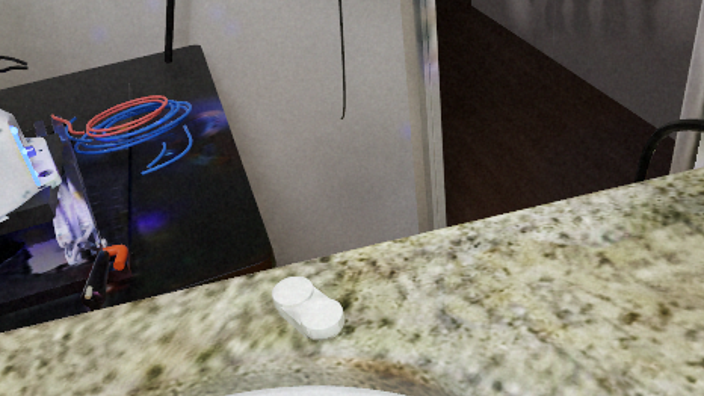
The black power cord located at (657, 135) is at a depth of 48 cm.
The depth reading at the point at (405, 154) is 166 cm.
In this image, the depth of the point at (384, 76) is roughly 152 cm.
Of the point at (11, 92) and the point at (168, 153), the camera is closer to the point at (168, 153).
